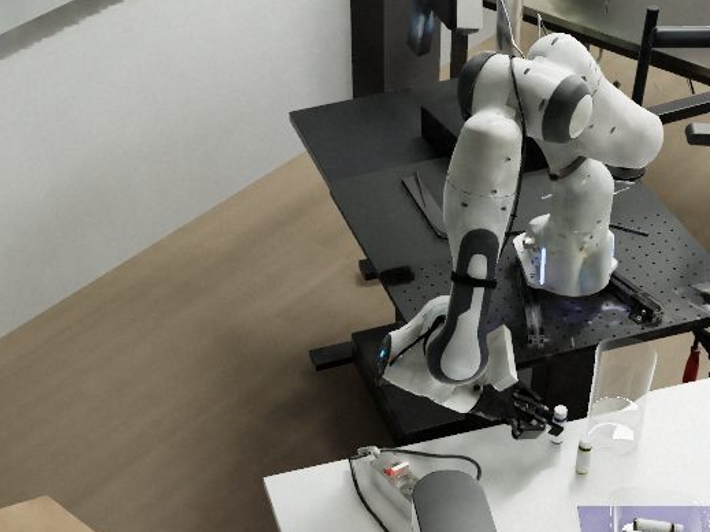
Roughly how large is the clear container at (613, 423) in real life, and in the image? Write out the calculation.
Physical size ≈ 21.1 cm
Opposite edges: (607, 451), (629, 338)
Apparent size = √((629 - 607)² + (451 - 338)²) = 115 px
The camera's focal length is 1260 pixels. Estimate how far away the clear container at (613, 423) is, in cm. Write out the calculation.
Depth = focal length · physical size / apparent size = 1260 · 21.1 / 115 = 231.2 cm
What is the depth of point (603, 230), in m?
2.361
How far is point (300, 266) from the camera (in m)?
3.916
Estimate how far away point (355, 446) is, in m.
3.335
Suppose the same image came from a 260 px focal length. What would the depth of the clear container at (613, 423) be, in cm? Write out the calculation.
Depth = focal length · physical size / apparent size = 260 · 21.1 / 115 = 47.7 cm
